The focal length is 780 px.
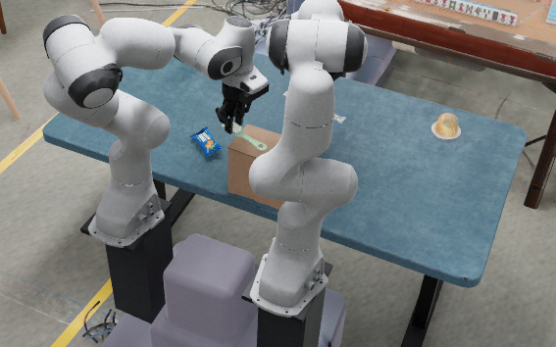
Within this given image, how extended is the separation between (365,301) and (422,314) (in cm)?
25.3

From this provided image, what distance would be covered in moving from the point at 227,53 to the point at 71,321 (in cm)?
139.5

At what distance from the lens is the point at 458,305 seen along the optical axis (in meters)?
2.975

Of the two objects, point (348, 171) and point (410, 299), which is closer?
point (348, 171)

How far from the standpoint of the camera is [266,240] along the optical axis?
317.3cm

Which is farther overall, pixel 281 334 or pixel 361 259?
pixel 361 259

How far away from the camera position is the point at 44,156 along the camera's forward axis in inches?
137.22

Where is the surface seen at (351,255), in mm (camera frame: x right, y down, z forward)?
(295, 329, 3136)

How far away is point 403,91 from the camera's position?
395.8 centimetres

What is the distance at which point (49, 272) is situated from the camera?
3000mm

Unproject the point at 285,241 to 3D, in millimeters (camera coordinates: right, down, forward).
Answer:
(19, 168, 1927)

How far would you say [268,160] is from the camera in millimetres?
1794

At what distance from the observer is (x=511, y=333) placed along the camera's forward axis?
2.890 m

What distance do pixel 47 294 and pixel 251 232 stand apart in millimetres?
835

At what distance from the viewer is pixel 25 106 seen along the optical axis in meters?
3.740

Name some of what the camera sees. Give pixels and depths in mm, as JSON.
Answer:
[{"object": "light green brush", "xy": [236, 129], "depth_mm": 2172}, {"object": "blue snack packet", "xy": [209, 144], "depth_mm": 2386}]

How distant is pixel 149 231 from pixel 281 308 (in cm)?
44.7

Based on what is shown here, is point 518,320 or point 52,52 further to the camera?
point 518,320
